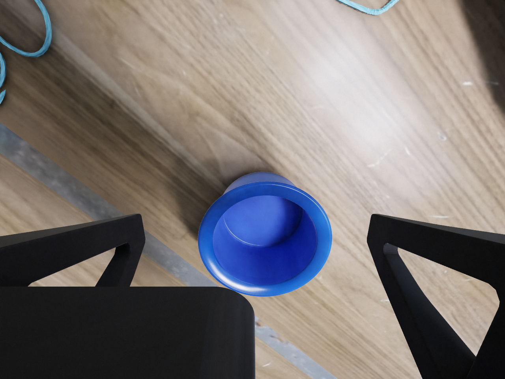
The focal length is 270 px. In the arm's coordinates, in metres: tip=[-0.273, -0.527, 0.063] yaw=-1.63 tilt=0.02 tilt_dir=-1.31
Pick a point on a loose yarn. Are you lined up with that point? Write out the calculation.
Loose yarn: at (42, 8)
Where the gripper would land: (254, 194)
Offset right in the image ≈ -0.120 m
Offset up in the image ≈ 0.097 m
Image right, in the arm's axes = (cos(yaw), sin(yaw)) = (cos(-1.63), sin(-1.63)) = (-0.059, -0.998)
Image up, in the arm's axes = (-sin(yaw), cos(yaw)) = (0.998, -0.059)
Move = offset right × image right + offset up × image up = -0.120 × (-0.059, -0.998) + 0.097 × (0.998, -0.059) = (0.104, 0.114) m
New position = tip + move = (-0.273, -0.527) + (0.104, 0.114) = (-0.169, -0.413) m
Distance to move = √(0.104² + 0.114²) = 0.154 m
Lined up (within 0.02 m)? 0.154 ≥ 0.02, so no
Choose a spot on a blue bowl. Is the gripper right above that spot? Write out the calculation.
Blue bowl: at (256, 250)
Where the gripper would land: (254, 194)
Offset right in the image ≈ 0.003 m
Offset up in the image ≈ -0.064 m
Image right, in the arm's axes = (cos(yaw), sin(yaw)) = (cos(-1.63), sin(-1.63)) = (-0.059, -0.998)
Image up, in the arm's axes = (-sin(yaw), cos(yaw)) = (0.998, -0.059)
Move = offset right × image right + offset up × image up = 0.003 × (-0.059, -0.998) + (-0.064) × (0.998, -0.059) = (-0.064, 0.001) m
New position = tip + move = (-0.273, -0.527) + (-0.064, 0.001) = (-0.337, -0.526) m
Distance to move = √((-0.064)² + 0.001²) = 0.064 m
Lined up (within 0.02 m)? 0.064 ≥ 0.02, so no
